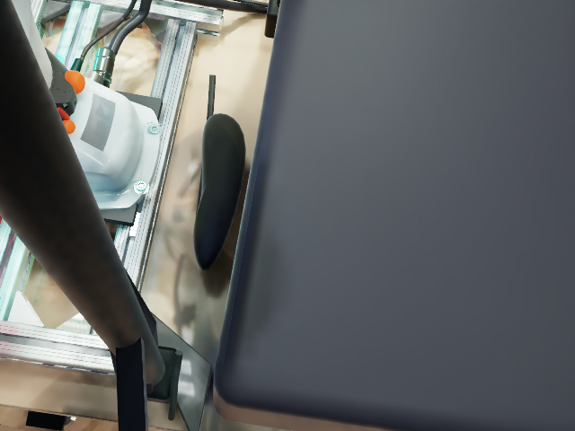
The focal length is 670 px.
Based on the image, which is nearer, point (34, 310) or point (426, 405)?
point (426, 405)

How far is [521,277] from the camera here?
62.3 cm

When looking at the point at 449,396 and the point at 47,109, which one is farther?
the point at 449,396

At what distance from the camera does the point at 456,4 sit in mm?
736

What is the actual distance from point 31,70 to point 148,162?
625mm

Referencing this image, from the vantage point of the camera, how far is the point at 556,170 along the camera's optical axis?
0.670m

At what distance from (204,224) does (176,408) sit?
21.0 cm

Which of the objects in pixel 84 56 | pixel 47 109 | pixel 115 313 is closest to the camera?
pixel 47 109

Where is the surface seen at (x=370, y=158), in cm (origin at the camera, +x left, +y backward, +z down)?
(-8.2, -65.3, -5.6)

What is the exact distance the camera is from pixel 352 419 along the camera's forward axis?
0.573m

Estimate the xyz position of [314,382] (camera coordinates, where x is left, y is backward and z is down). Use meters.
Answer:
(-0.023, -0.568, 0.143)

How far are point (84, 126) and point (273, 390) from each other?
35.3 centimetres

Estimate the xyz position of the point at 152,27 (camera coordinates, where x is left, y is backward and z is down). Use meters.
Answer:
(0.182, -0.893, -0.253)

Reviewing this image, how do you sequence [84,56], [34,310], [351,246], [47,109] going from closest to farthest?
[47,109], [351,246], [34,310], [84,56]

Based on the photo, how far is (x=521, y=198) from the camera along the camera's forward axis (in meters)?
0.654

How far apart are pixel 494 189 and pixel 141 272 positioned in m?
0.405

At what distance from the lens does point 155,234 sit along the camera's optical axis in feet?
2.692

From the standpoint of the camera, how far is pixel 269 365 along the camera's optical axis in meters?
0.569

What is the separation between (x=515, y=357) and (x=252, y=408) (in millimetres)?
237

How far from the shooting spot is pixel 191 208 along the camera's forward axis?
83.8 centimetres

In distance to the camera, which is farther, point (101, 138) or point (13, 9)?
point (101, 138)

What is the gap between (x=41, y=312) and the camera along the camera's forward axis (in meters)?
0.773

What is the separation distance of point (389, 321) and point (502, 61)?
318 millimetres
